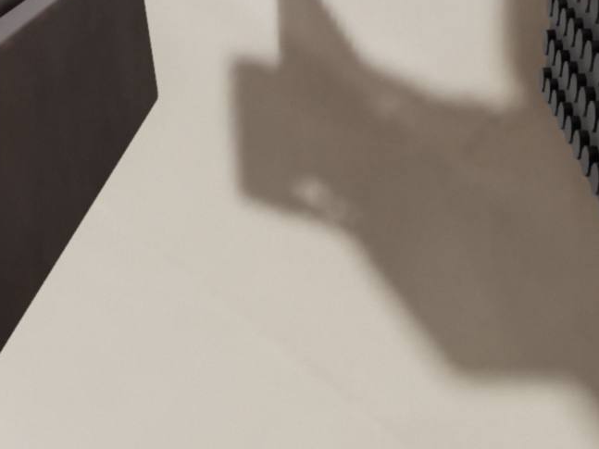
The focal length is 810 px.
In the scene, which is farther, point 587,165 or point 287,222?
point 287,222

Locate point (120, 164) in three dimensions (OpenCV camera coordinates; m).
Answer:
(-0.043, -0.014, 0.200)

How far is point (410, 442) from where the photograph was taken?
8.87 inches

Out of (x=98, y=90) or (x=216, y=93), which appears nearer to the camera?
(x=98, y=90)

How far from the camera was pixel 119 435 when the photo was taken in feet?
0.780

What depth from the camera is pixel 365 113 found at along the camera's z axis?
0.186 meters

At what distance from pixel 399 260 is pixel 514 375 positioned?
0.045 meters

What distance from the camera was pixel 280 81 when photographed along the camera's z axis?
0.186 meters

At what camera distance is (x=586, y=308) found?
200mm

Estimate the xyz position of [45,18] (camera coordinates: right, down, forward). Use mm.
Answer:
(-22, -18, 73)

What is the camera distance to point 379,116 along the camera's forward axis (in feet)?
0.610

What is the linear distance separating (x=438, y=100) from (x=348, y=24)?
0.026 metres

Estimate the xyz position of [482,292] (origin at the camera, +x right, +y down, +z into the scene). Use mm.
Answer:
(46, 17, 202)

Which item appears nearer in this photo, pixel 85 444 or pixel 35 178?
pixel 35 178

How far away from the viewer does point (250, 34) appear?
182 mm

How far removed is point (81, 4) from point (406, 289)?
137 mm

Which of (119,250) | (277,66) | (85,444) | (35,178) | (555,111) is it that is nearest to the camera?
(35,178)

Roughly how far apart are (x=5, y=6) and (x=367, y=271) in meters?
0.141

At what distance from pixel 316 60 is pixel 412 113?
0.025 metres

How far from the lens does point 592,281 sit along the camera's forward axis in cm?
19.6

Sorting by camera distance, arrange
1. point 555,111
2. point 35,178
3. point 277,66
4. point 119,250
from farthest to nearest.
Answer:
point 119,250 → point 277,66 → point 555,111 → point 35,178

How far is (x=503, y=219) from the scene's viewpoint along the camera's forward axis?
0.193 meters

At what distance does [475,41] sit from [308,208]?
0.183 feet
